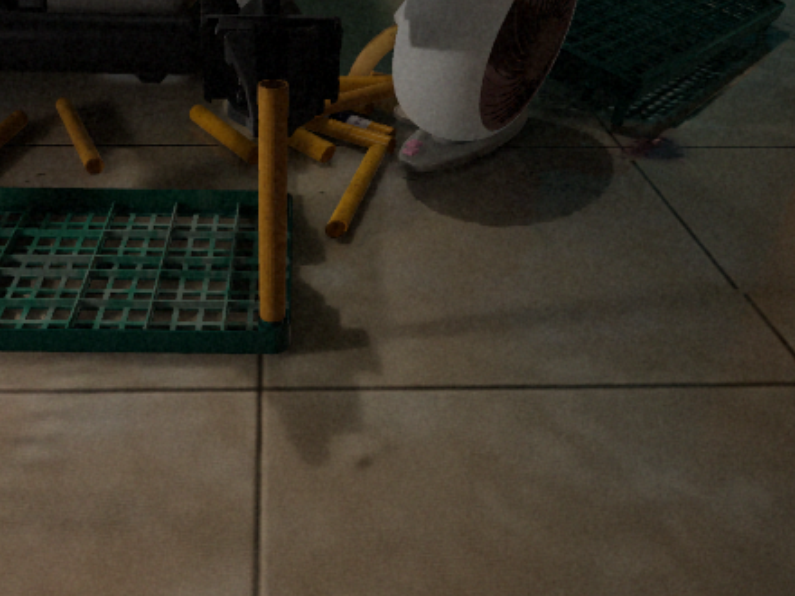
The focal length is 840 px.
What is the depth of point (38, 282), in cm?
70.8
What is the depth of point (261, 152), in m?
0.556
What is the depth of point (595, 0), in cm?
116.6
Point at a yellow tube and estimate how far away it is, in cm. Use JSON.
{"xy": [268, 132], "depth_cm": 54.5}
